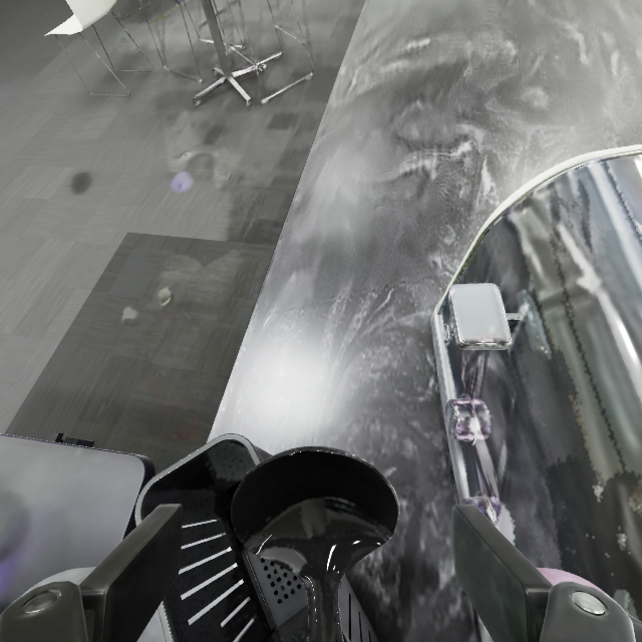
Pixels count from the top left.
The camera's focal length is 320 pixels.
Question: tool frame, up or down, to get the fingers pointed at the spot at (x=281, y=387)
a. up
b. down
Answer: a.

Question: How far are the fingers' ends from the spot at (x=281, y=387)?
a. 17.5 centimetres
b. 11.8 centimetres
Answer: a.

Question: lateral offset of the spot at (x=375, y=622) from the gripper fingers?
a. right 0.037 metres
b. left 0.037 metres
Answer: a.

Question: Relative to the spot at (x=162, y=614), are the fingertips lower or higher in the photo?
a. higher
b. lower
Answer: a.

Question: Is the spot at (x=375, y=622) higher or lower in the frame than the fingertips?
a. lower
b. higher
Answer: a.

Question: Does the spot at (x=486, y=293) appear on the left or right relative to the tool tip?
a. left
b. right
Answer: b.

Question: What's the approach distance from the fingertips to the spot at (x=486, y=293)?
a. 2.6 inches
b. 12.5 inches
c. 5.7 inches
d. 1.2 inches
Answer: d.

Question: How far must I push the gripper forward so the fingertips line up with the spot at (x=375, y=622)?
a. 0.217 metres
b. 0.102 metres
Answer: b.

